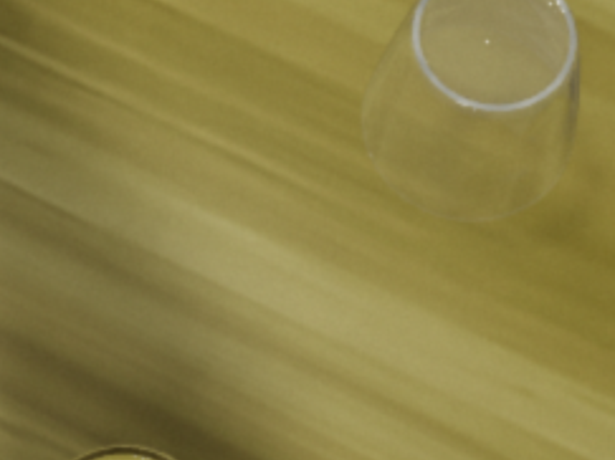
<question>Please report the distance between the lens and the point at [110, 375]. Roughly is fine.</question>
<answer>69 cm</answer>
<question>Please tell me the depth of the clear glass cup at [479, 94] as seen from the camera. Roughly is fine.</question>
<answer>65 cm</answer>
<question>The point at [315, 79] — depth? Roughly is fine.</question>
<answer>73 cm</answer>
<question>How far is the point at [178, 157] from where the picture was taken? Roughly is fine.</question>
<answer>72 cm</answer>
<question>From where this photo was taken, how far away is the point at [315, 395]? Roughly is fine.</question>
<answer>69 cm</answer>
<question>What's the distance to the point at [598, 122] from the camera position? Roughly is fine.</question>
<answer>73 cm</answer>
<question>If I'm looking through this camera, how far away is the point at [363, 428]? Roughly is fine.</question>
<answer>69 cm</answer>
